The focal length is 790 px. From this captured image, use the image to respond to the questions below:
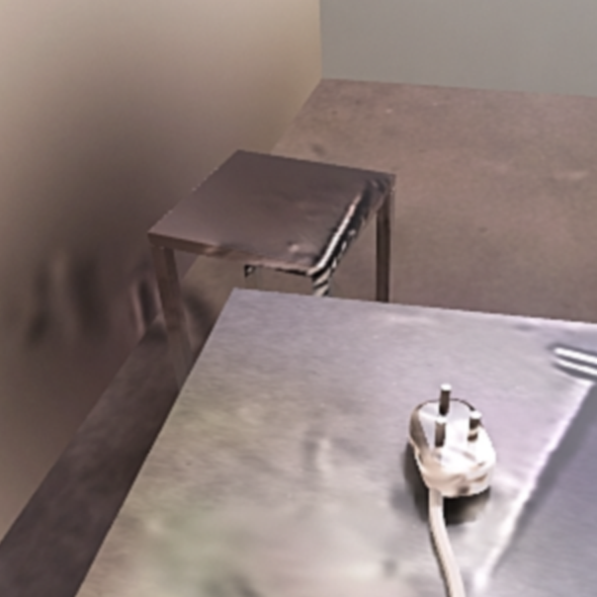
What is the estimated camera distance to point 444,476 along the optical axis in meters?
0.437

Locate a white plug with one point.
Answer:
[460, 466]

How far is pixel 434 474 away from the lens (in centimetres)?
44.1

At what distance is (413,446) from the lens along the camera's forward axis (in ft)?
1.547

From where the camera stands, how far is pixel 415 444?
0.465 metres

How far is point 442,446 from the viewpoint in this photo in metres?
0.449

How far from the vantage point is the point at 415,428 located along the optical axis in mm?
466
